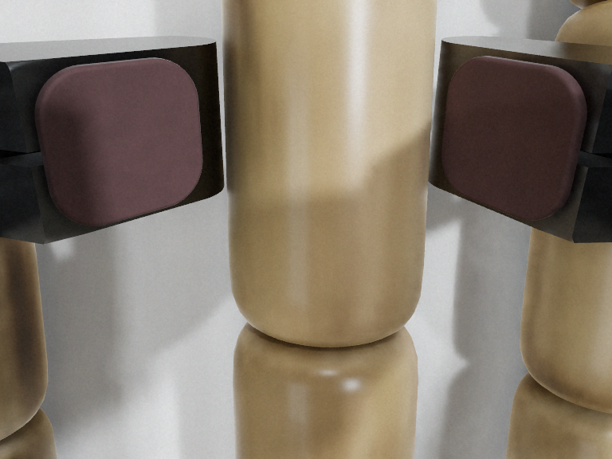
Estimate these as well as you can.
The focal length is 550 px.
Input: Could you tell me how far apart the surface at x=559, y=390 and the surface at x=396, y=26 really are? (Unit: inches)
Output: 4.2
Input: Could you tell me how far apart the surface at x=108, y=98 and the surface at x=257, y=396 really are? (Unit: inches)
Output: 2.8
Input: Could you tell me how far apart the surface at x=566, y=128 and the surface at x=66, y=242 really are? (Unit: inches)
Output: 5.9
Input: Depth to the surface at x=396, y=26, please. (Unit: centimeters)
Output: 10.6
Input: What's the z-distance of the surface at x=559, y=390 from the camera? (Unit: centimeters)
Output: 15.1
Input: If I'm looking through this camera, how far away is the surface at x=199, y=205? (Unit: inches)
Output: 7.0
